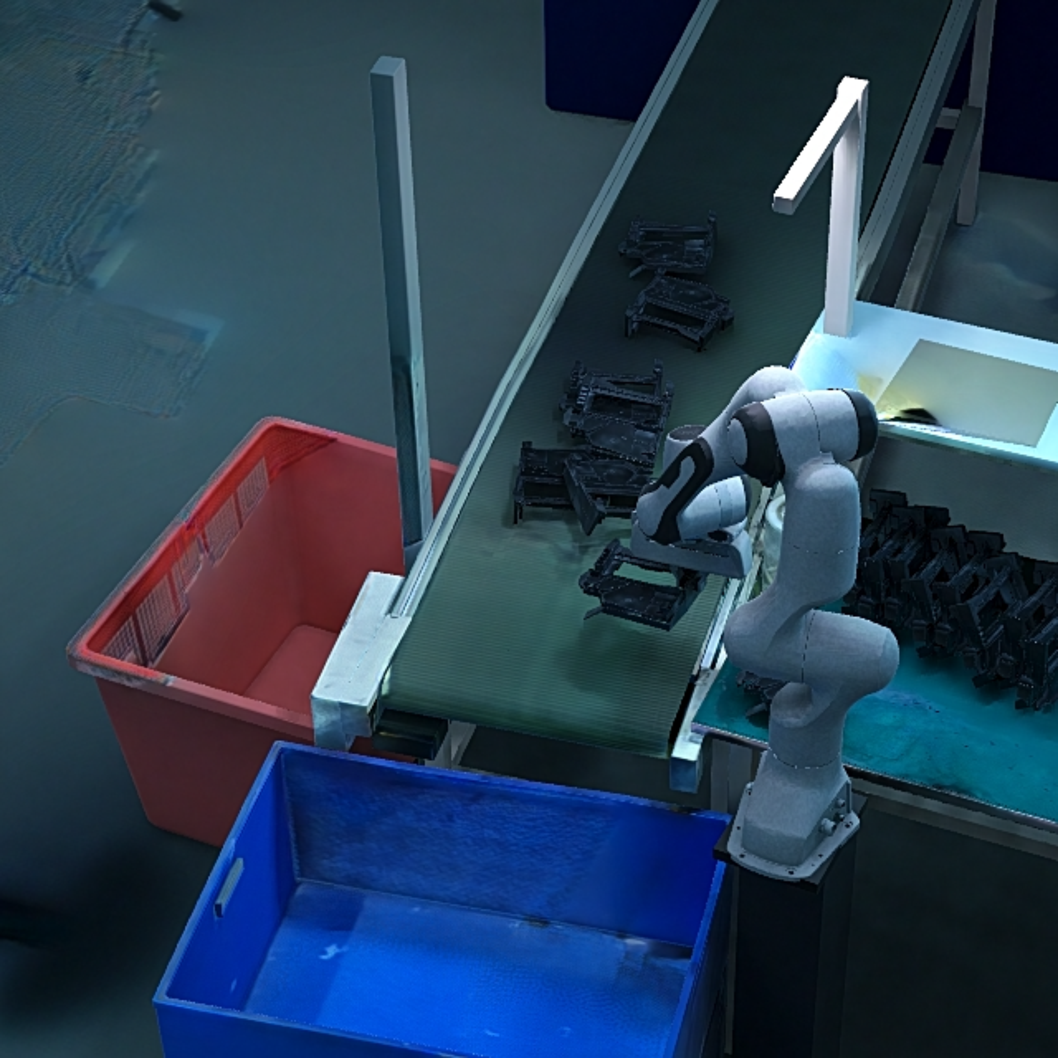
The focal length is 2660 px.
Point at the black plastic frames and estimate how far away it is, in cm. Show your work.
Position in the image: (691, 295)
Endpoints: (635, 300), (732, 320)
Span in pixels = sqrt((732 - 635)**2 + (320 - 300)**2) = 99 px
Actual span ~ 19.1 cm
Distance from the camera = focal length * actual span / span in pixels = 2660 * 19.1 / 99 = 513.2 cm
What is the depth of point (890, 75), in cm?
581.7
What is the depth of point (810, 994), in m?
4.23
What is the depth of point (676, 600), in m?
4.28
